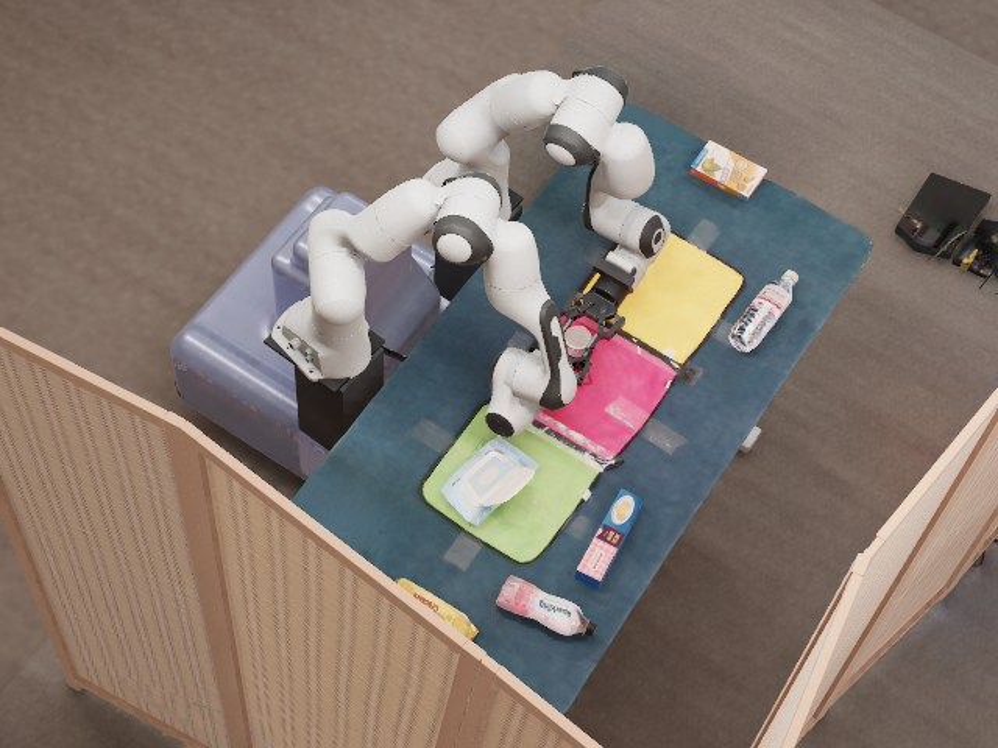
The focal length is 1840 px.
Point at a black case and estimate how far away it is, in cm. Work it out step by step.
Pixel: (950, 217)
Endpoints: (914, 197), (967, 232)
Size in pixels = √((967 - 914)² + (232 - 197)²) = 64 px
Actual size ≈ 17.4 cm
Distance = focal length · actual size / size in pixels = 1840 · 17.4 / 64 = 500.2 cm
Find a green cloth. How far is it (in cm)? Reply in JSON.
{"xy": [521, 536], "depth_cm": 381.4}
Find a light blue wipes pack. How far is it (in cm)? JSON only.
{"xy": [485, 486], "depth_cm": 383.1}
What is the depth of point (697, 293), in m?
4.143
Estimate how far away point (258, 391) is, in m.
4.349
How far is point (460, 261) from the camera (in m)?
3.501
